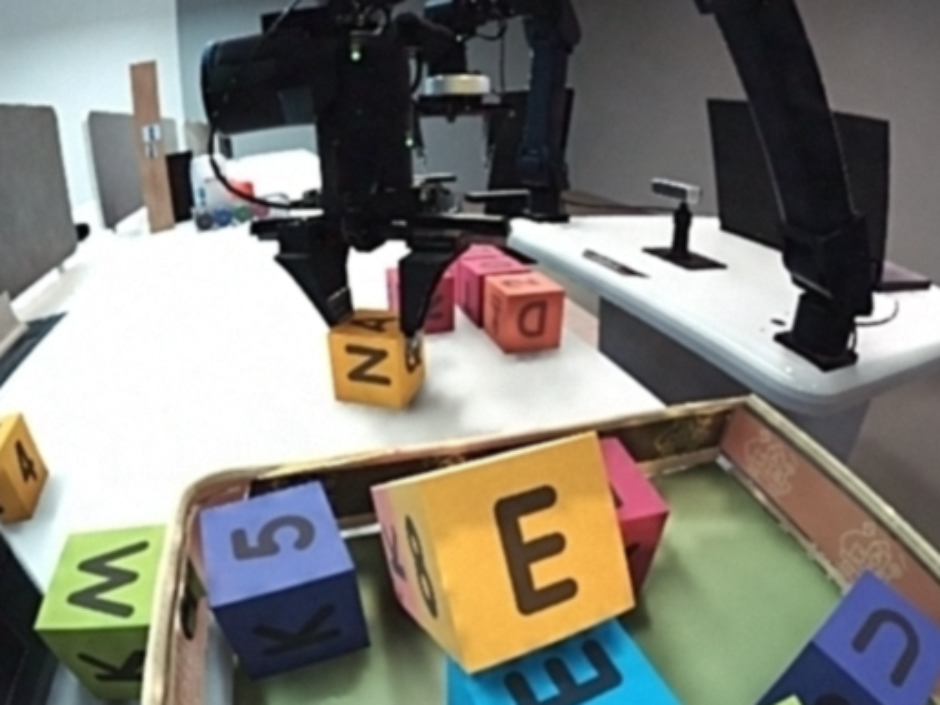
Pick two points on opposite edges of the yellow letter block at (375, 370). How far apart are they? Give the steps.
Physical span ~ 6.8 cm
Edge pixels: (375, 308), (375, 406)
Apparent span = 406 - 308 = 98 px
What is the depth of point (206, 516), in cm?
18.0
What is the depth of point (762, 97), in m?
0.269
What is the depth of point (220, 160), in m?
0.964
